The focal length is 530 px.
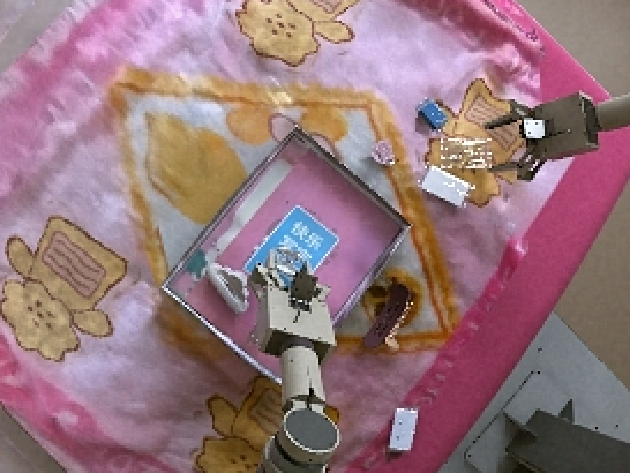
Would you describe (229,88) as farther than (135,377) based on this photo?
Yes

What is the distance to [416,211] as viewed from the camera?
2.771 ft

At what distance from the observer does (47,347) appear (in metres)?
0.76

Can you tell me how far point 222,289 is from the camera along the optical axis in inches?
29.99

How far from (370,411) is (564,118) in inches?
21.16

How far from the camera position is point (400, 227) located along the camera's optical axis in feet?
2.73

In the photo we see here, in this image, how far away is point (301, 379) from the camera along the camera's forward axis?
53.5 cm

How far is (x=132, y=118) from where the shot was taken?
2.587 ft

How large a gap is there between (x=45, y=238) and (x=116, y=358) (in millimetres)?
208

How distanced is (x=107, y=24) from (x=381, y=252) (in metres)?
0.58

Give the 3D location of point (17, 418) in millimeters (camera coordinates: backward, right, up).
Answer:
(-732, -473, -302)

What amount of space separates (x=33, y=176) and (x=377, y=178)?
0.55 metres

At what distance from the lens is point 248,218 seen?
799 mm

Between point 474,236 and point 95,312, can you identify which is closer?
point 95,312

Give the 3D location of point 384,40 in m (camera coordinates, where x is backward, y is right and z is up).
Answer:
(-0.852, 0.114, 0.331)

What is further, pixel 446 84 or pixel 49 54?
pixel 446 84

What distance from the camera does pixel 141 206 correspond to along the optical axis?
783 mm
